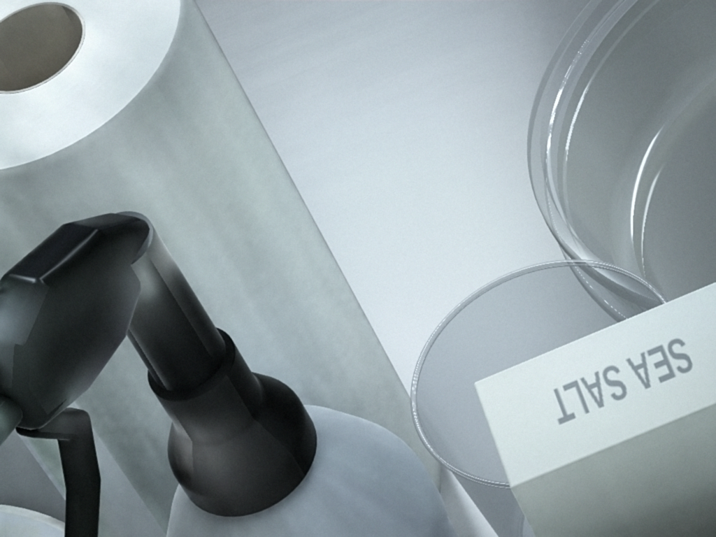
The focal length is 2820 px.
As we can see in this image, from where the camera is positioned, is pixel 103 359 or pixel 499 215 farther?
pixel 499 215

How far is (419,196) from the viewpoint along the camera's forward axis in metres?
1.25

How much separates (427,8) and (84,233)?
0.49m

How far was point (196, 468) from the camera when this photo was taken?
0.94 meters

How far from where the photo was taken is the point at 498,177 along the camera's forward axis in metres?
1.24

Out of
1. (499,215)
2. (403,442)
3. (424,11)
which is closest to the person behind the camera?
(403,442)

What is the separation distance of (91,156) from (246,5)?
45.7 cm

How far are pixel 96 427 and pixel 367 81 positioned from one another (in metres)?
0.32

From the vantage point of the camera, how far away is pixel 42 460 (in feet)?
3.54

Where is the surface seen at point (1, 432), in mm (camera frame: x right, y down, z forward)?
(-105, 48, 831)

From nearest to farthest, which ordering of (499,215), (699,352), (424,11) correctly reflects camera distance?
(699,352)
(499,215)
(424,11)

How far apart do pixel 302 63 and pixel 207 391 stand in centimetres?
43.7

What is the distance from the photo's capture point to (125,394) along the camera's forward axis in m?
1.01

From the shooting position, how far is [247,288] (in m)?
0.99

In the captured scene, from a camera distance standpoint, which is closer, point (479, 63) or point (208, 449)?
point (208, 449)

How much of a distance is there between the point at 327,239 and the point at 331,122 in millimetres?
72

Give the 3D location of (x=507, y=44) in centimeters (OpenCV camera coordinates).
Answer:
(6.8, -10.2, 128.8)

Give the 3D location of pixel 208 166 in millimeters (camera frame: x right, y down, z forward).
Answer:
(-51, -35, 956)

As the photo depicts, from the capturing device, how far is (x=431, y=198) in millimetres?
1242

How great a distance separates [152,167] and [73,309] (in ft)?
0.34

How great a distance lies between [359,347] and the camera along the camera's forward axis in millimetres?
1063

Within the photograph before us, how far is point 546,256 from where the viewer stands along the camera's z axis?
1198 mm

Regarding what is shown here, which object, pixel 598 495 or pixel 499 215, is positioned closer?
pixel 598 495
